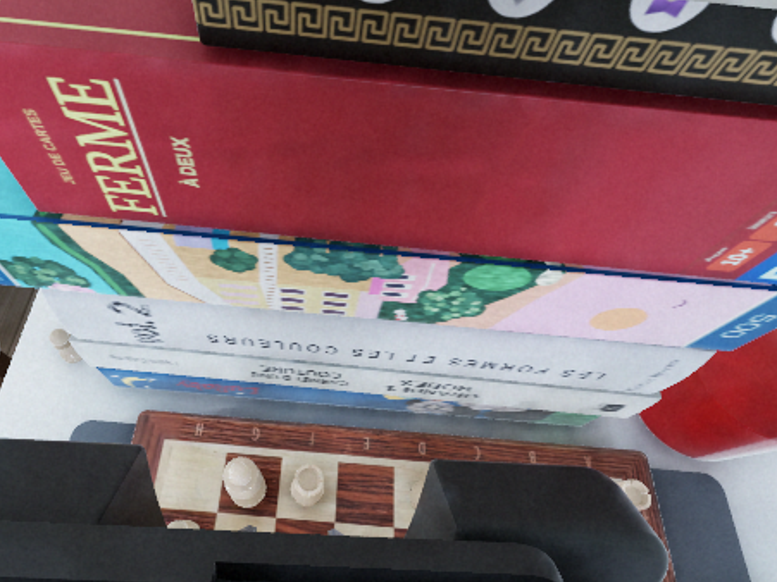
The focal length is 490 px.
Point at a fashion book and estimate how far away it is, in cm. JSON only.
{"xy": [588, 396], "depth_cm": 25.7}
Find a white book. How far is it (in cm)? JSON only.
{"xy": [288, 343], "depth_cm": 23.3}
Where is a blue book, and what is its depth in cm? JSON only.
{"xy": [479, 410], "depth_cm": 29.7}
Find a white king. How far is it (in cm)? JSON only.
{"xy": [238, 470], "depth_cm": 20.7}
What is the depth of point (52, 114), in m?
0.130
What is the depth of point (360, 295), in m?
0.194
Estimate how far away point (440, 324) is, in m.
0.211
